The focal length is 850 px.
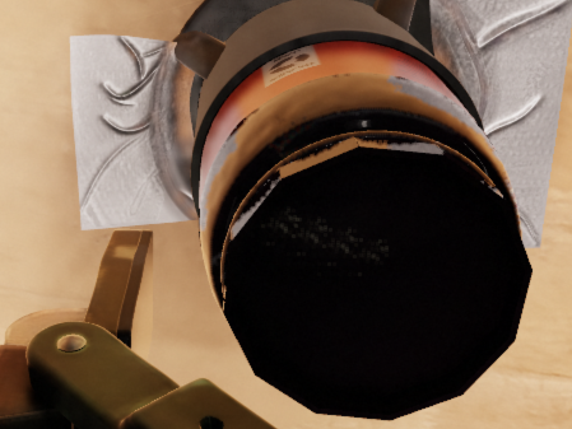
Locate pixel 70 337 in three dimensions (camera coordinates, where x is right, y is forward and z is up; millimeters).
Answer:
(-28, 111, -16)

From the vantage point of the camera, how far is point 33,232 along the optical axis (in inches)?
11.99

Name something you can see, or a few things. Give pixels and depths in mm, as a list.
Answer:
- jar [303,192]: 169 mm

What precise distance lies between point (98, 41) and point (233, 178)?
126 mm

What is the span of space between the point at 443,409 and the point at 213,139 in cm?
18.1

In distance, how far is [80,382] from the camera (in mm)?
104

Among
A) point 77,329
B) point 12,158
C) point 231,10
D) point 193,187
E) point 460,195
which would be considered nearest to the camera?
point 77,329

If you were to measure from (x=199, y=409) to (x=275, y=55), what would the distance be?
13.8cm

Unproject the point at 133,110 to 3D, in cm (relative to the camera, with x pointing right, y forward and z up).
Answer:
(-5.3, 29.0, 3.6)

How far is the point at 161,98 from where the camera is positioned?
284 mm

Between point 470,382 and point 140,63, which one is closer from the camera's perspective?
point 470,382

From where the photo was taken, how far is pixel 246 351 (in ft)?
0.57

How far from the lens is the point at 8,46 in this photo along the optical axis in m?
0.28

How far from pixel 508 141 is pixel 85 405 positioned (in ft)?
0.75

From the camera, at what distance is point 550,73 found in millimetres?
294

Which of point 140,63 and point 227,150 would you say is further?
point 140,63

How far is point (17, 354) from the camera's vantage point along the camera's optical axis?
0.386 ft

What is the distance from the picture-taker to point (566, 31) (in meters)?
0.29
